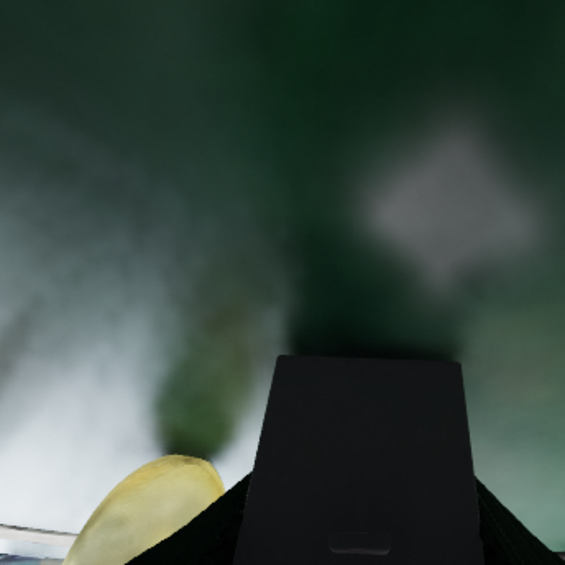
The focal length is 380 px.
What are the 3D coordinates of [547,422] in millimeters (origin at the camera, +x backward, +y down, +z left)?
(-87, 40, -75)

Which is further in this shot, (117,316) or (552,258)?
(117,316)

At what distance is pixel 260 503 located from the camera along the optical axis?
6.1 centimetres

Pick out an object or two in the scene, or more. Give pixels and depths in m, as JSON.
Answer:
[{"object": "black plastic housing", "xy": [317, 503], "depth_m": 0.059}]

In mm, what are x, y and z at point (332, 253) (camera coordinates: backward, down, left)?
(-62, -4, -9)

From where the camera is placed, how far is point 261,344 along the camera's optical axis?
8.5 cm

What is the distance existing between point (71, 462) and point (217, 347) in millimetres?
134

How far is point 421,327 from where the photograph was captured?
70 mm

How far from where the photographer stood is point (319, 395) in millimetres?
73

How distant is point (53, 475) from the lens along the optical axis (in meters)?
0.20

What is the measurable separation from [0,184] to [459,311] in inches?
2.89

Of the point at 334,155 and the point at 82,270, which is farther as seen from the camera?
the point at 82,270

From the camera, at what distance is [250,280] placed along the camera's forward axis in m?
0.07

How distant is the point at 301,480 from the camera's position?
62 millimetres

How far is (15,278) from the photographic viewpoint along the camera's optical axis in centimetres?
8.5

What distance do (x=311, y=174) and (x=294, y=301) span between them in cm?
2.6

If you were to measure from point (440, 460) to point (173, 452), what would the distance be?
0.12m
